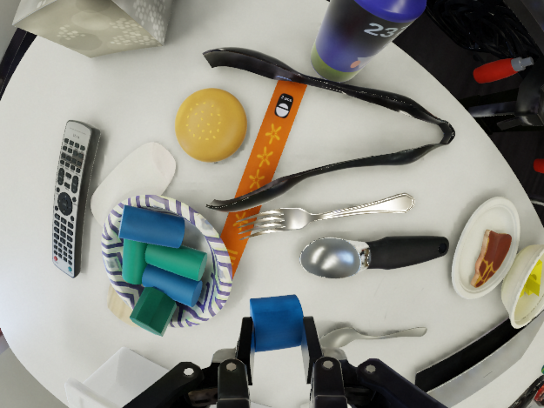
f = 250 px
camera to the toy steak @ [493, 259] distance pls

roughly 24.2 cm

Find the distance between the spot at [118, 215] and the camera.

roughly 21.0 cm

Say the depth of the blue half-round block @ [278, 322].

roughly 12.8 cm

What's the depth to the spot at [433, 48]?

roughly 85.2 cm

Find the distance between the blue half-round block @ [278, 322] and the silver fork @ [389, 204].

roughly 17.9 cm

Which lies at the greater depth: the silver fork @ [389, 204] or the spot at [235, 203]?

the silver fork @ [389, 204]

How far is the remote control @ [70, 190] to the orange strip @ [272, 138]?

roughly 24.1 cm

